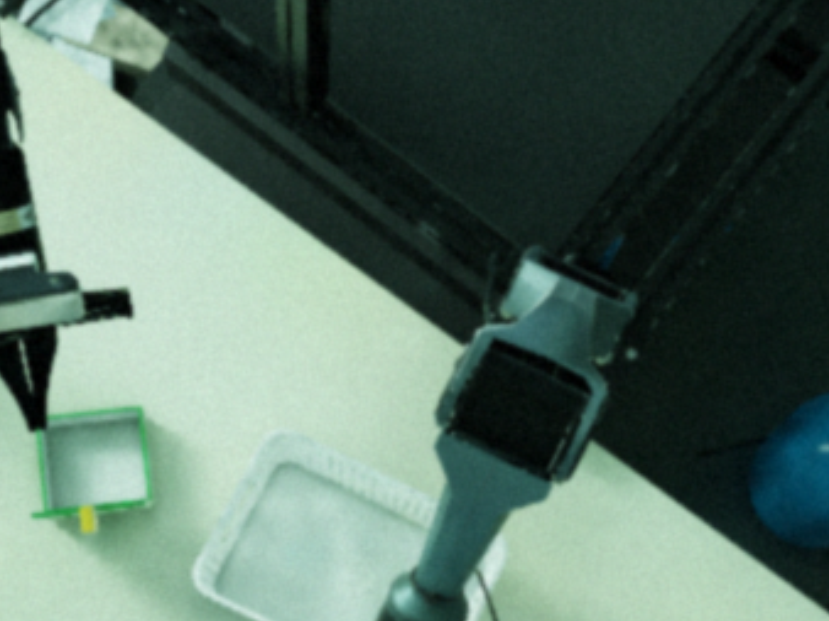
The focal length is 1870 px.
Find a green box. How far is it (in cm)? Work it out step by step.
Location: (87, 467)
Opposite edges: (41, 476), (149, 465)
Size in pixels = √((149 − 41)² + (476 − 465)²) = 109 px
Actual size ≈ 8.5 cm
Depth = focal length × actual size / size in pixels = 1870 × 8.5 / 109 = 145.8 cm
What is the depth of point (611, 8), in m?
1.71
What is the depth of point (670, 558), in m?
1.61
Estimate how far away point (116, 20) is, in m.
2.35
